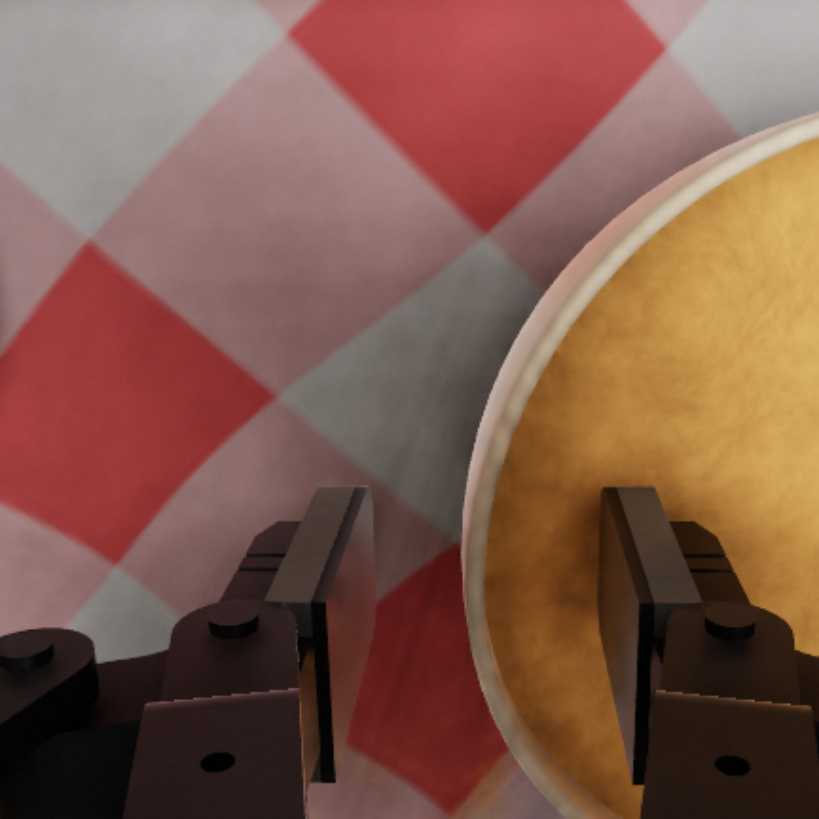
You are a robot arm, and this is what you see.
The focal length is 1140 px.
- Report the depth value at the surface at (292, 2).
(1) 354 millimeters
(2) 168 millimeters
(3) 744 millimeters
- (2)
- Is the surface at (622, 789) further left than the gripper is?
(1) Yes
(2) No
- (2)
- Q: lateral offset of the surface at (292, 2) from the end effector's fingertips.
(1) left 29 millimeters
(2) right 29 millimeters
- (1)
- How far ahead of the fingertips is the surface at (622, 789), measured along the gripper's pointing direction, in millimetres?
- 7 millimeters
